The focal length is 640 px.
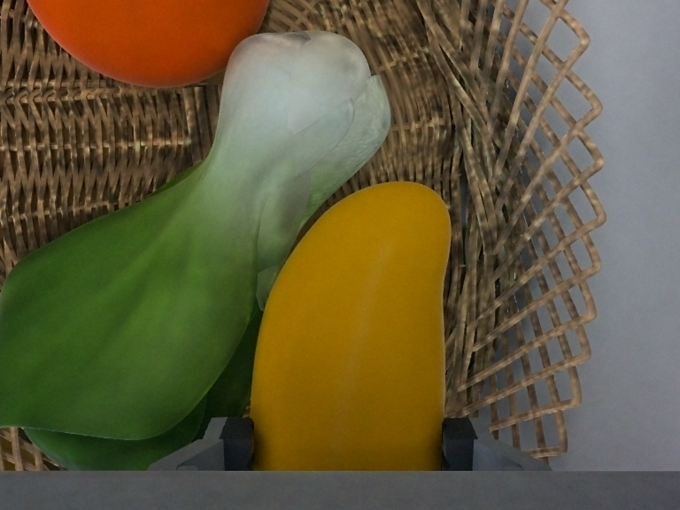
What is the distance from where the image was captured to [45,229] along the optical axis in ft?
0.82

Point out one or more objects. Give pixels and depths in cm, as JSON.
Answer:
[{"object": "tan wicker basket", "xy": [445, 65], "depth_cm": 22.2}]

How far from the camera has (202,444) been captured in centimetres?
18.8

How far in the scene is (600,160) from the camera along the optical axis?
0.619 feet

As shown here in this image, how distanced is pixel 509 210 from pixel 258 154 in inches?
3.79

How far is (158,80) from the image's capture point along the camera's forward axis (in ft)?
0.65

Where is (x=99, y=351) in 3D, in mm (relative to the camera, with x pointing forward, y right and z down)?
(213, -80, 32)

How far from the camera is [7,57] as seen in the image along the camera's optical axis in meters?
0.23

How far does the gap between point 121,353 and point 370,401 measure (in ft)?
0.28

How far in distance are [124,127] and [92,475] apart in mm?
135

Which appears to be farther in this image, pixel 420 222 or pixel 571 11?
pixel 571 11

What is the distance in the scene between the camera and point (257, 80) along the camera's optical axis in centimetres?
19.3

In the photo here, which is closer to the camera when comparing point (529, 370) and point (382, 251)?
point (382, 251)

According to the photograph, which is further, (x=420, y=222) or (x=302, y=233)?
(x=302, y=233)

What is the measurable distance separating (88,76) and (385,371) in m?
0.16

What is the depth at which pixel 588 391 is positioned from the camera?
0.852ft

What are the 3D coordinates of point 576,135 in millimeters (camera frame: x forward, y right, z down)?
(195, 72, -37)

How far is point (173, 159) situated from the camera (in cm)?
24.6
